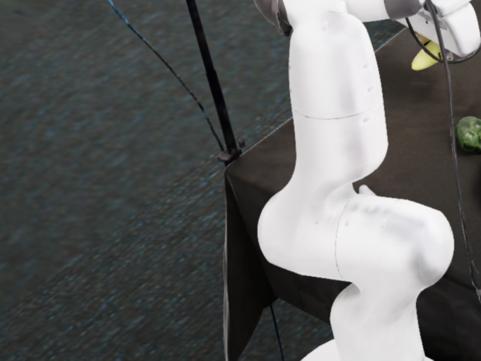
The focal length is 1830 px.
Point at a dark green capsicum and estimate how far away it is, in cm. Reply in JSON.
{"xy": [477, 136], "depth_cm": 269.1}
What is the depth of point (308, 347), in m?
3.276
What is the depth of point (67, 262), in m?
3.604
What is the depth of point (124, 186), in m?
3.767
